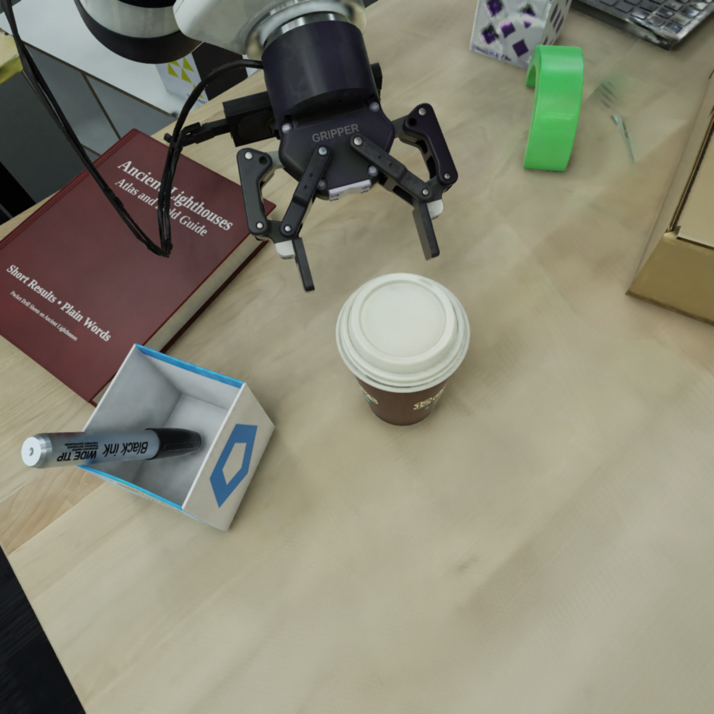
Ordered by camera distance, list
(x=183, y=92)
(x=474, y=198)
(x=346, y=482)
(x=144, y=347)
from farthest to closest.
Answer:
1. (x=183, y=92)
2. (x=474, y=198)
3. (x=346, y=482)
4. (x=144, y=347)

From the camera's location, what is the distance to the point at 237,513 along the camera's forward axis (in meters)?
0.414

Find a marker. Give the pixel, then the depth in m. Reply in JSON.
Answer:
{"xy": [56, 456], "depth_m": 0.314}

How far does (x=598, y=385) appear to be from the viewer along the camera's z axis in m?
0.441

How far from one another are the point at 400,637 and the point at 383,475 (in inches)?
4.45

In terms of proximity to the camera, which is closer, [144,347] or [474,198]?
[144,347]

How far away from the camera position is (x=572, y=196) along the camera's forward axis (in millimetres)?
531

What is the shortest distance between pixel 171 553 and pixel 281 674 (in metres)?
0.119

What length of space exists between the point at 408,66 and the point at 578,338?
39.7 centimetres

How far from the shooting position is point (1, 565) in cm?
126.3

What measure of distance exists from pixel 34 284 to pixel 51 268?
0.020 metres

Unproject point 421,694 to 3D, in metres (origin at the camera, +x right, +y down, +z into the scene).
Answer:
(0.043, 0.223, 0.353)

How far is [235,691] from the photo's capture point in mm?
360

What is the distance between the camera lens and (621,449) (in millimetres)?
416

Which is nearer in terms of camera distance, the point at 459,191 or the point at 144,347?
the point at 144,347

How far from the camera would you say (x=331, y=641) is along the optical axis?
1.214 ft

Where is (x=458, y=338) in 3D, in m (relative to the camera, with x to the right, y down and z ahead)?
(0.064, -0.012, 0.339)

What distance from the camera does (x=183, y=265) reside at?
0.478 metres
